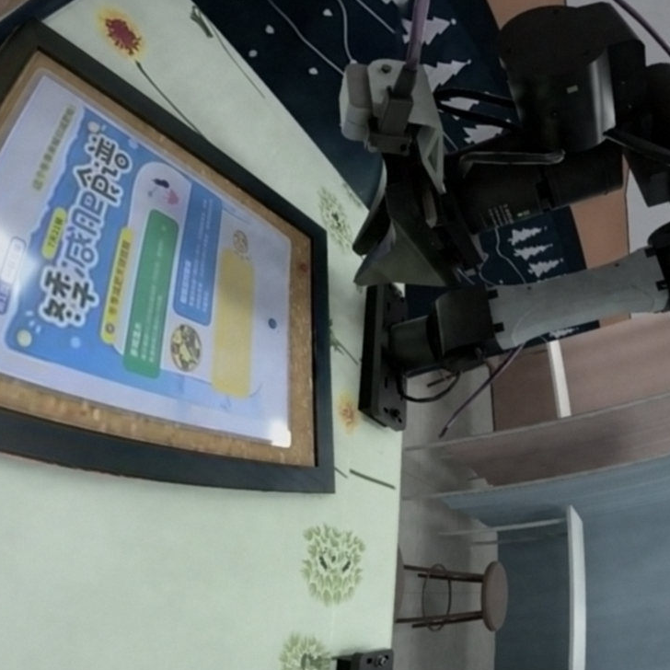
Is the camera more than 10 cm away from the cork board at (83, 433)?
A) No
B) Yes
B)

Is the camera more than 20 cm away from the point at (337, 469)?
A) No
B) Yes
B)

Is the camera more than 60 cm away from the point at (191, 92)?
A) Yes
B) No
B)

